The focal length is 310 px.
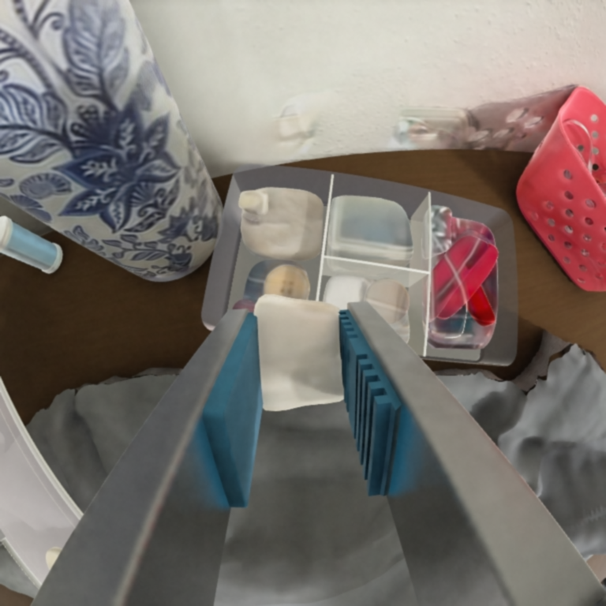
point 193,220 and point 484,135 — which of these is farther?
point 484,135

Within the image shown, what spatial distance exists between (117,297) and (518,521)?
213 mm

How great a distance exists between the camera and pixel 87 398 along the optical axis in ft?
0.432

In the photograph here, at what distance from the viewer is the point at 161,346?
17.2cm

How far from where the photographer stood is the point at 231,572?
0.339 feet

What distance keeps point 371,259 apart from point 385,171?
7.8 centimetres

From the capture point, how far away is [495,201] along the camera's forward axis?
0.191m

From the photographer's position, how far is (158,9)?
7.3cm

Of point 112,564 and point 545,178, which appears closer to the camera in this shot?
point 112,564

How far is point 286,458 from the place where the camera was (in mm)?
155

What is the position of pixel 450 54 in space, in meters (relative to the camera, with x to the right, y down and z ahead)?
(0.082, -0.137, 0.118)

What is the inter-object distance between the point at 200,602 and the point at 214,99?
18.4 centimetres

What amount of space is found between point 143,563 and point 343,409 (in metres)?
0.134

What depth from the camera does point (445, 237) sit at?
0.509 feet

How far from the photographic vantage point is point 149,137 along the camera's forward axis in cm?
8.1

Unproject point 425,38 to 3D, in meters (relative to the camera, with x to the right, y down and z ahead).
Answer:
(0.062, -0.135, 0.108)

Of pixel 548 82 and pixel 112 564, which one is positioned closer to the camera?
pixel 112 564
